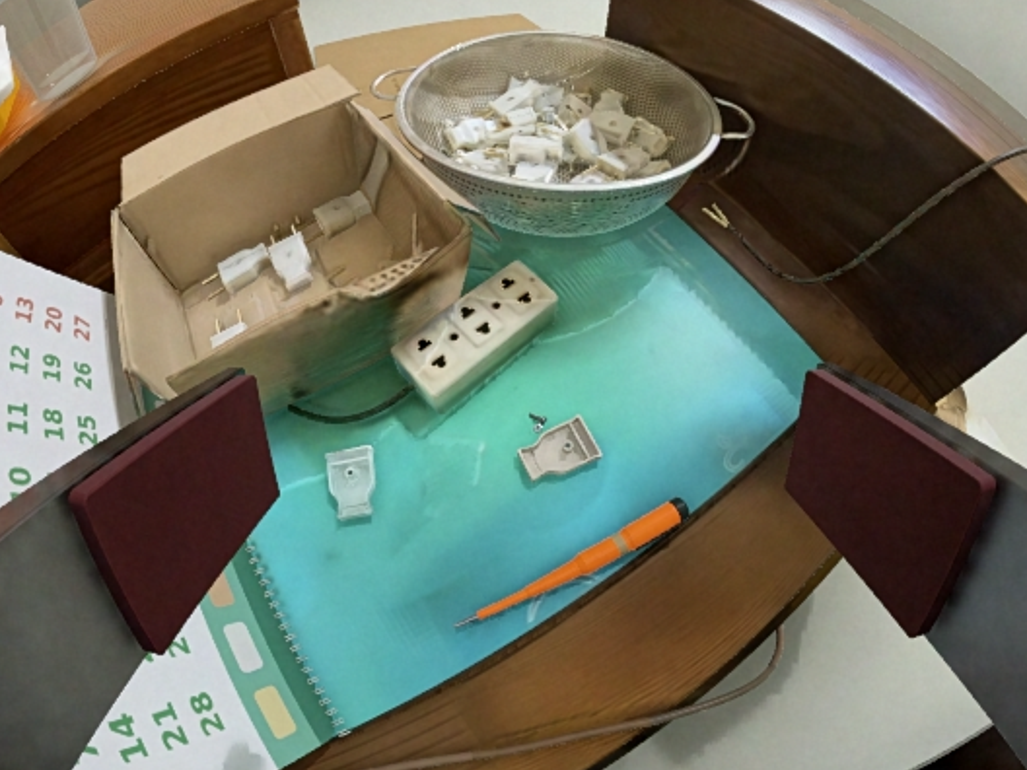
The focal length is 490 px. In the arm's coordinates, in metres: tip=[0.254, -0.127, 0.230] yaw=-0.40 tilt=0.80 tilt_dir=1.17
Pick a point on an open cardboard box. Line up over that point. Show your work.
Open cardboard box: pixel (337, 319)
Spot straight below the gripper: (530, 564)
Gap right in the image ≈ -0.094 m
Gap up in the image ≈ 0.105 m
Image right, in the arm's axes = (cos(yaw), sin(yaw)) = (cos(-0.40), sin(-0.40)) = (0.921, -0.389)
Image up, in the arm's axes = (-sin(yaw), cos(yaw)) = (0.389, 0.921)
Move = gap right × image right + gap up × image up = -0.094 × (0.921, -0.389) + 0.105 × (0.389, 0.921) = (-0.046, 0.133) m
Goal = tip + move = (0.254, -0.127) + (-0.046, 0.133) = (0.208, 0.006) m
Length of the move = √((-0.046)² + 0.133²) = 0.141 m
Lined up already (within 0.02 m)? 0.141 ≥ 0.02, so no
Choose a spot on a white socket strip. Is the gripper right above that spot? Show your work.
White socket strip: pixel (524, 300)
Spot straight below the gripper: (530, 564)
Gap right in the image ≈ -0.002 m
Gap up in the image ≈ 0.153 m
Image right, in the arm's axes = (cos(yaw), sin(yaw)) = (cos(-0.40), sin(-0.40)) = (0.921, -0.389)
Image up, in the arm's axes = (-sin(yaw), cos(yaw)) = (0.389, 0.921)
Move = gap right × image right + gap up × image up = -0.002 × (0.921, -0.389) + 0.153 × (0.389, 0.921) = (0.058, 0.142) m
Goal = tip + move = (0.254, -0.127) + (0.058, 0.142) = (0.312, 0.015) m
Length of the move = √(0.058² + 0.142²) = 0.153 m
Lined up (within 0.02 m)? 0.153 ≥ 0.02, so no
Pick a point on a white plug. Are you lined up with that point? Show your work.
White plug: pixel (296, 259)
Spot straight below the gripper: (530, 564)
Gap right in the image ≈ -0.171 m
Gap up in the image ≈ 0.200 m
Image right, in the arm's axes = (cos(yaw), sin(yaw)) = (cos(-0.40), sin(-0.40)) = (0.921, -0.389)
Image up, in the arm's axes = (-sin(yaw), cos(yaw)) = (0.389, 0.921)
Move = gap right × image right + gap up × image up = -0.171 × (0.921, -0.389) + 0.200 × (0.389, 0.921) = (-0.080, 0.251) m
Goal = tip + move = (0.254, -0.127) + (-0.080, 0.251) = (0.174, 0.124) m
Length of the move = √((-0.080)² + 0.251²) = 0.263 m
Lined up (within 0.02 m)? 0.263 ≥ 0.02, so no
